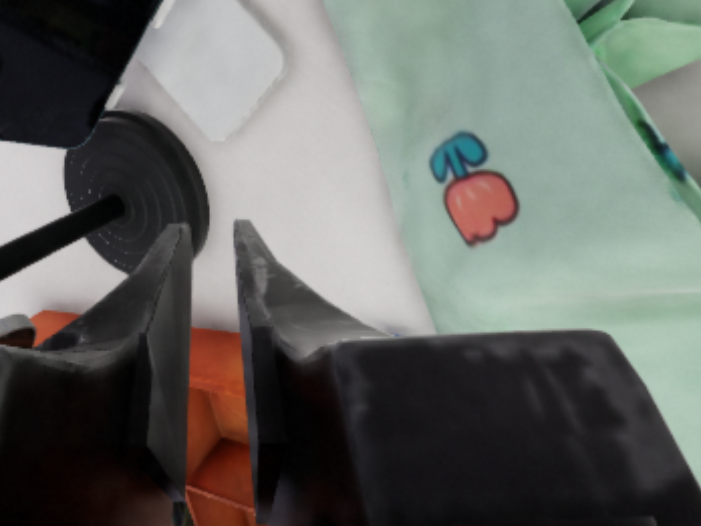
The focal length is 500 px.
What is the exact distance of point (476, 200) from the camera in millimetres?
192

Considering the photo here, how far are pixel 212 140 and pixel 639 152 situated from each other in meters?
0.187

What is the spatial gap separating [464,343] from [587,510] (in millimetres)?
11

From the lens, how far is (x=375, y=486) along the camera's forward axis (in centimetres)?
3.3

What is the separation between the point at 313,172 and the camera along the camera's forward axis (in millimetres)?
255

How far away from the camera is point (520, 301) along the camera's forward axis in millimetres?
215

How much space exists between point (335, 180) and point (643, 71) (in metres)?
0.126

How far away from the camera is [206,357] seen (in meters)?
0.303

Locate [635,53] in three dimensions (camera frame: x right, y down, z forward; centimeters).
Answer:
(7.9, -6.5, 16.6)

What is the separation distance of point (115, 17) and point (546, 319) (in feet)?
0.696

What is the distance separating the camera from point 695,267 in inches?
6.07

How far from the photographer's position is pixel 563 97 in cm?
15.6

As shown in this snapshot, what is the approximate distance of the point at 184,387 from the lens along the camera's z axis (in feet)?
0.396

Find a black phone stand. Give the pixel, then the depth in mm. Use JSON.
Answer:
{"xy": [137, 198], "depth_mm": 276}

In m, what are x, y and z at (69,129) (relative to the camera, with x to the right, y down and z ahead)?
(-0.139, -0.066, 0.215)
